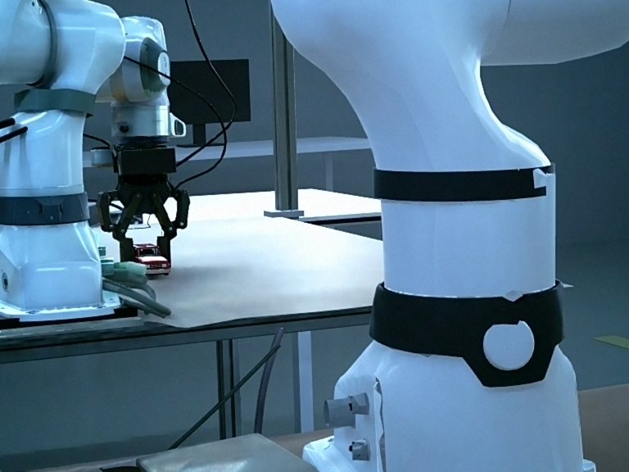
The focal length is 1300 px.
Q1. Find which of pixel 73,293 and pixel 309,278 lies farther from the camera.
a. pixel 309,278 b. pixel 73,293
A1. a

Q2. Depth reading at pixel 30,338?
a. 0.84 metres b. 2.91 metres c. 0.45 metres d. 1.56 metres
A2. d

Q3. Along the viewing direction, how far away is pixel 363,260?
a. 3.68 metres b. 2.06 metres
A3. b

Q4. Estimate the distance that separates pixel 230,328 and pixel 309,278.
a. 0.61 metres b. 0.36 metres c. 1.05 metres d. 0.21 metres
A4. d

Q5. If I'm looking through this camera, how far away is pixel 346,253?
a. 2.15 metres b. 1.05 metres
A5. a

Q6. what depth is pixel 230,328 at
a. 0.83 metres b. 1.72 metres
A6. b

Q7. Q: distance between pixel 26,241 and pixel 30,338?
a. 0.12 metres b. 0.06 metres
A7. a

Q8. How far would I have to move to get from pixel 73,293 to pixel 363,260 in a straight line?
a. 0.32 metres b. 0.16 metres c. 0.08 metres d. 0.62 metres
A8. d

